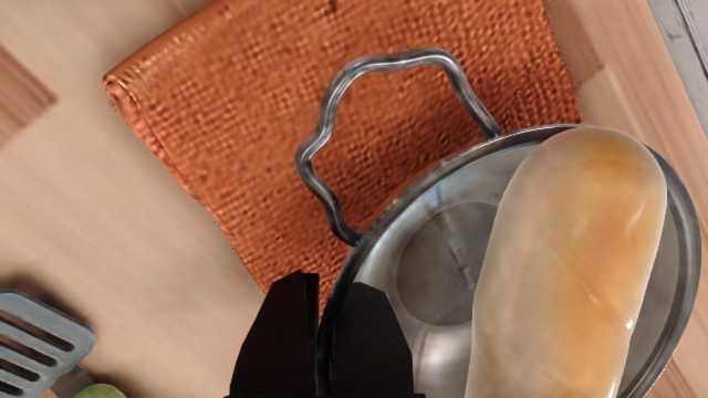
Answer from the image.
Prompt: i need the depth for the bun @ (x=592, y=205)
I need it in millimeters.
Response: The depth is 130 mm.

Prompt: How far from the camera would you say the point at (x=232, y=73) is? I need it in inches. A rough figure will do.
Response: The camera is 7 in from the point at (x=232, y=73).

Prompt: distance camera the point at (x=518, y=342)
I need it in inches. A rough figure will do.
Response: Its depth is about 6 in.

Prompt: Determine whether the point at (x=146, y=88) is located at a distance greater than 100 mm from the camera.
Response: yep

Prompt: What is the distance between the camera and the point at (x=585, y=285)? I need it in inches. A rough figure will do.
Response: Close to 5 in.

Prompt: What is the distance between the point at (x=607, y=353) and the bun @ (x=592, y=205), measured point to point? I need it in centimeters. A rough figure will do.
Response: About 3 cm.

